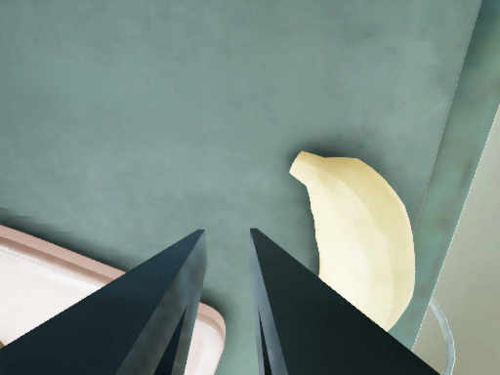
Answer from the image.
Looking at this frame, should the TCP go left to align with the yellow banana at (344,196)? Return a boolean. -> false
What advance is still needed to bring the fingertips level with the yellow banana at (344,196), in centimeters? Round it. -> About 5 cm, forward only.
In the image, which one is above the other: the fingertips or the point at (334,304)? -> The fingertips appear above the point at (334,304) in the image.
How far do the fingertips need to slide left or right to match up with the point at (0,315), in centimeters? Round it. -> My estimate is 12 cm to the left.
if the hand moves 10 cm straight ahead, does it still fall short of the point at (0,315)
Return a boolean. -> false
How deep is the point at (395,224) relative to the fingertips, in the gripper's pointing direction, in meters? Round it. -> About 0.04 m.
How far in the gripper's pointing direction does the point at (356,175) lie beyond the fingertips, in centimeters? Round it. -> Close to 5 cm.
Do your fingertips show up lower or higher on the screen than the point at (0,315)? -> The fingertips are higher in the picture.
